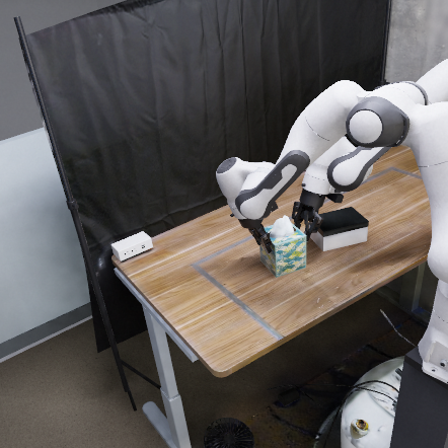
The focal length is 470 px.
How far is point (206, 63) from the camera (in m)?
1.687
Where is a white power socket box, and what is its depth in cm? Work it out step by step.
Pixel: (122, 248)
Edge pixels: (113, 254), (150, 238)
Size in the image = sqrt((150 - 113)^2 + (254 - 238)^2) = 40 px
Real size ≈ 15.6 cm
Distance from the camera = focal length * real size / size in the image = 470 * 15.6 / 40 = 183.3 cm
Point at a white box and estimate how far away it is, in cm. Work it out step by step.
Pixel: (326, 241)
Edge pixels: (314, 241), (366, 237)
Size in the image = sqrt((366 - 314)^2 + (241 - 237)^2) = 52 px
Real size ≈ 17.3 cm
Distance from the camera = focal length * real size / size in the image = 470 * 17.3 / 52 = 156.4 cm
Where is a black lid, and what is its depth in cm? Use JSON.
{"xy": [341, 221], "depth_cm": 161.1}
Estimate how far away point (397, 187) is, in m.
1.900
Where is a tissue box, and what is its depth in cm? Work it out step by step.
Pixel: (289, 246)
Edge pixels: (266, 266), (306, 240)
Size in the image = sqrt((306 - 266)^2 + (266 - 240)^2) = 48 px
Real size ≈ 15.8 cm
Distance from the camera = focal length * real size / size in the image = 470 * 15.8 / 48 = 154.7 cm
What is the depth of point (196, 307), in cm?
148.8
